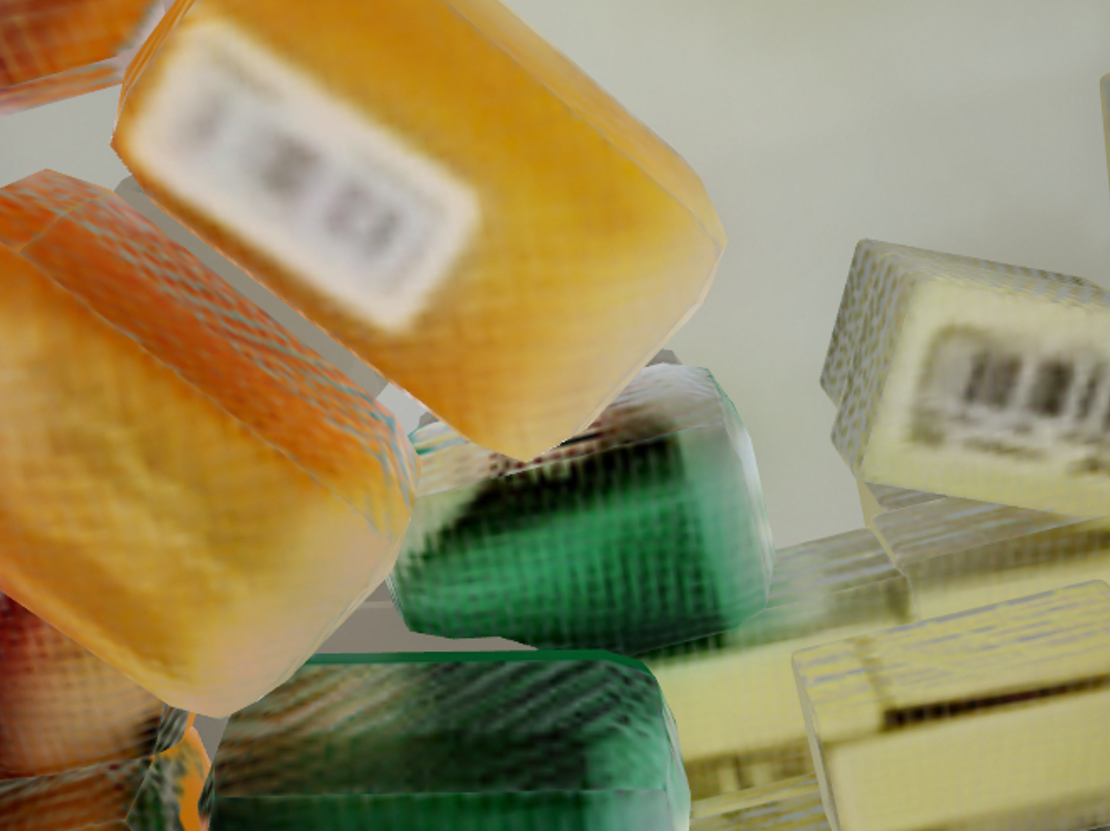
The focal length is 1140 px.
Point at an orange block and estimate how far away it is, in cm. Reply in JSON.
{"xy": [128, 418], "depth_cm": 7.1}
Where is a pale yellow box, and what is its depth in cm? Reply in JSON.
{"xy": [1055, 707], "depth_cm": 10.4}
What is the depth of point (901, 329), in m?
0.104
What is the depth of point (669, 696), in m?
0.115
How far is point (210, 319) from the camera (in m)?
0.076
